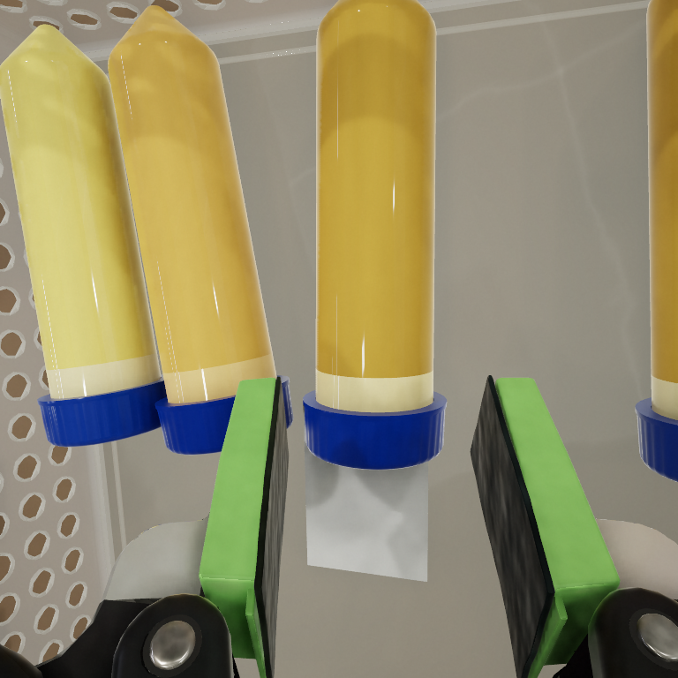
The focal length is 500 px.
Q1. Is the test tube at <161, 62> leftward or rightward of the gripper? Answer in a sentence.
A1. The test tube at <161, 62> lies to the gripper's left.

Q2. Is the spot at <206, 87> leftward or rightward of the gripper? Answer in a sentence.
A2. The spot at <206, 87> lies to the gripper's left.

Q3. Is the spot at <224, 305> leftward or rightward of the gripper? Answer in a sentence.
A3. The spot at <224, 305> lies to the gripper's left.

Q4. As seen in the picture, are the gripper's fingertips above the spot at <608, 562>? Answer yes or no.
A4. Yes.

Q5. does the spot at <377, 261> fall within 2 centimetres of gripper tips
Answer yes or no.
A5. No.

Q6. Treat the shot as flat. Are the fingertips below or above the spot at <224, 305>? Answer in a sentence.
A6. The fingertips appear below the spot at <224, 305> in the shot.

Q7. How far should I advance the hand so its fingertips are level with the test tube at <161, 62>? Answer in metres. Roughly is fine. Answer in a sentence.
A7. The approach-axis offset between the TCP and the test tube at <161, 62> is 0.06 metres.

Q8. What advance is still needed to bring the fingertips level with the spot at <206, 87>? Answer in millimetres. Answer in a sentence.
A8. The spot at <206, 87> lies ahead of the gripper tips, along the gripper axis, by 64 millimetres.

